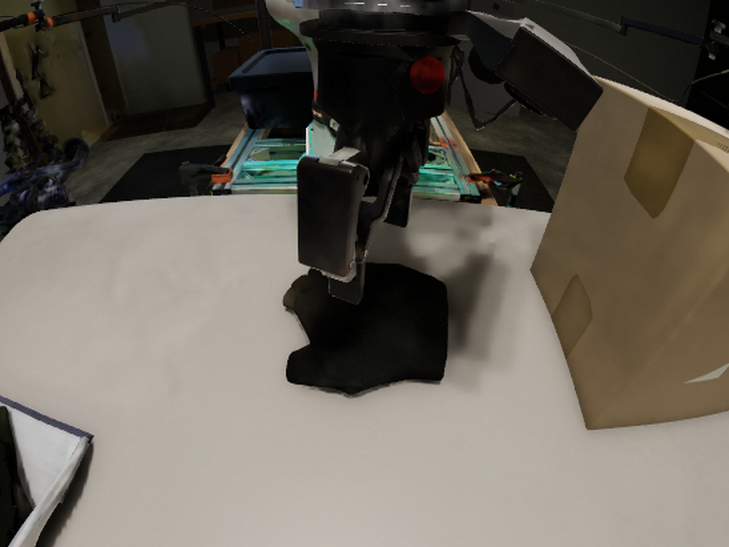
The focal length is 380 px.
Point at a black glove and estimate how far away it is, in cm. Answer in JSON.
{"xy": [358, 350], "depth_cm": 28.1}
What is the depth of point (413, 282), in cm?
31.7
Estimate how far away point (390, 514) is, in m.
0.220
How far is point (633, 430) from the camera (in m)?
0.230
